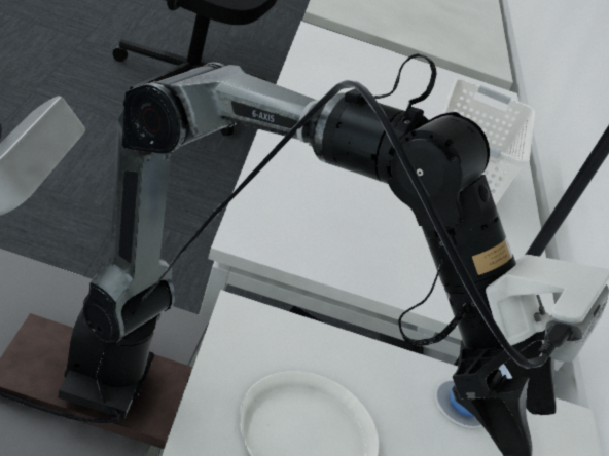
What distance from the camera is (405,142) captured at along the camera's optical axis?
0.555m

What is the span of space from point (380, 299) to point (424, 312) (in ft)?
0.247

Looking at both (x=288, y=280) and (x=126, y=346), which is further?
(x=288, y=280)

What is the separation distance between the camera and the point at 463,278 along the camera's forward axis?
0.389 meters

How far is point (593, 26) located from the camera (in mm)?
1762

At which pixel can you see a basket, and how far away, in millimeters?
[502, 154], 1415 millimeters

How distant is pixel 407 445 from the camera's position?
0.999 metres

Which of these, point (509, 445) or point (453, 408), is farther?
point (453, 408)

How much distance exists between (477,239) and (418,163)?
7.1 cm

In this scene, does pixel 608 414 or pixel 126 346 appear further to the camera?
pixel 608 414

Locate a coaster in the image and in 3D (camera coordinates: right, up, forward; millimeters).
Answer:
(441, 393), at (199, -241, 1087)

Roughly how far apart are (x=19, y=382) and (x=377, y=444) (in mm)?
459

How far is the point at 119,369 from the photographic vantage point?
90.0 cm

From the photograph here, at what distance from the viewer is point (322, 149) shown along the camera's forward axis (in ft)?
1.952

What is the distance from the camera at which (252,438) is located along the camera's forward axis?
930 millimetres

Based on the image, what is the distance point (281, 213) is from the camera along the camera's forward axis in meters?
1.318

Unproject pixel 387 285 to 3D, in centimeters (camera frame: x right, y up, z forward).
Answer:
(13.7, -9.5, 124.7)

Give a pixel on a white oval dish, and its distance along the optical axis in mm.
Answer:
[297, 435], 952 mm

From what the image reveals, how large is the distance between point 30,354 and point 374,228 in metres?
0.650

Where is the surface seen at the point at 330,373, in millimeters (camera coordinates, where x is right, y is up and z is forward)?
(37, -206, 1060)
